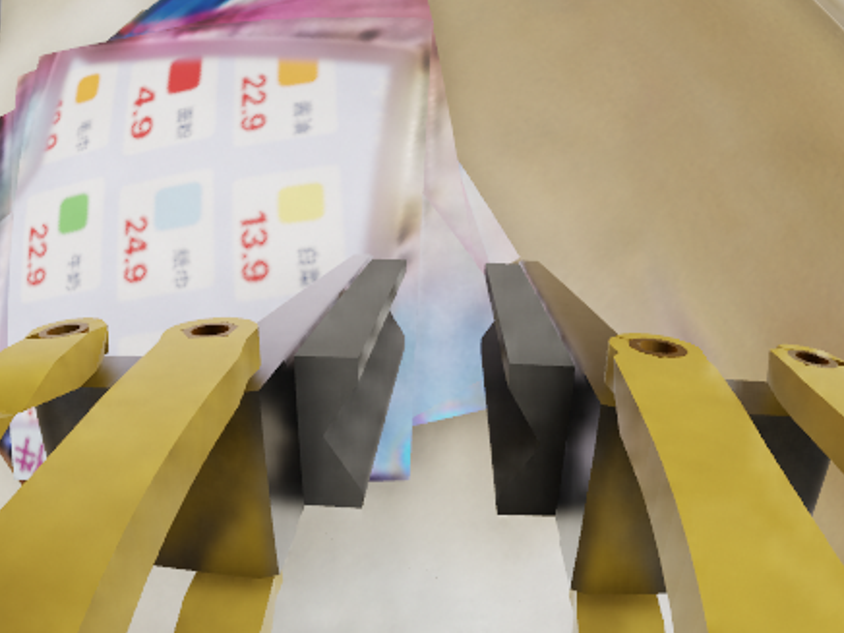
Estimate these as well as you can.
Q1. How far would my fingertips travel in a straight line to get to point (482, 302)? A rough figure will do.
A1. Around 3 centimetres.

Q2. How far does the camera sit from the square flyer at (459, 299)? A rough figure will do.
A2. Around 16 centimetres.

